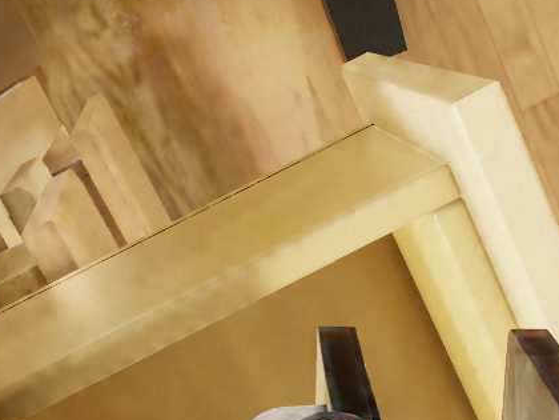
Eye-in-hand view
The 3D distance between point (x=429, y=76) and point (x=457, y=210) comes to 4.8 cm.
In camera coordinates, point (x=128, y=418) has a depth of 42.4 cm.
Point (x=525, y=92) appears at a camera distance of 118.7 cm.
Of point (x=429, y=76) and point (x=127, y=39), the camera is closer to point (x=429, y=76).
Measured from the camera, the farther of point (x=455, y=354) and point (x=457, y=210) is point (x=455, y=354).
